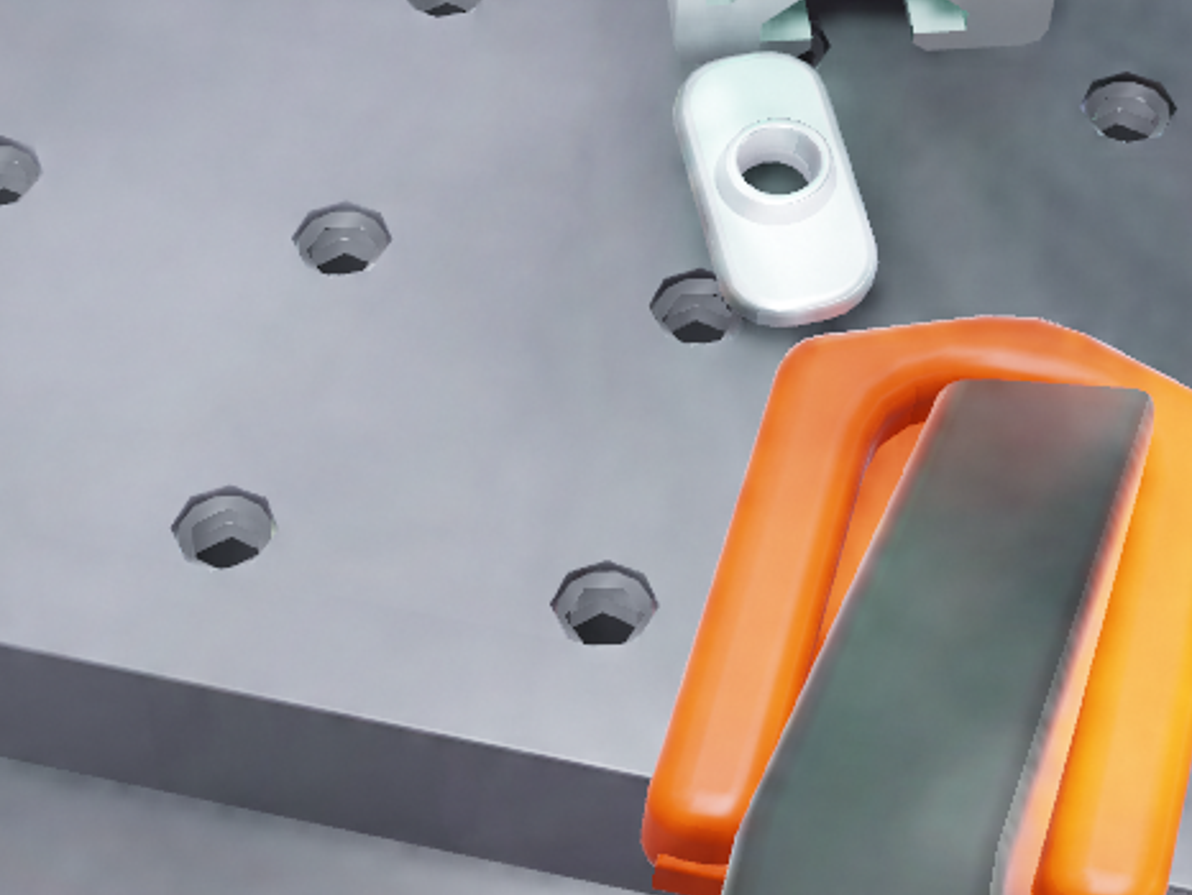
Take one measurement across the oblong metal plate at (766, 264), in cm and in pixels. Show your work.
True size: about 1.1 cm
Edges: (698, 210), (851, 167)
Apparent size = sqrt((851 - 698)^2 + (210 - 167)^2) = 159 px
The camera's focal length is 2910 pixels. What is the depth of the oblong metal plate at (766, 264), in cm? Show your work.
Distance from the camera = focal length * true size / apparent size = 2910 * 1.1 / 159 = 20.1 cm
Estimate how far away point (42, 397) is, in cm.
19.4
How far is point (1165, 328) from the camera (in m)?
0.198
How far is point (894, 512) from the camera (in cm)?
17.0
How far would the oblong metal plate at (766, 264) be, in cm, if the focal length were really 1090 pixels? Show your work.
Distance from the camera = focal length * true size / apparent size = 1090 * 1.1 / 159 = 7.5 cm
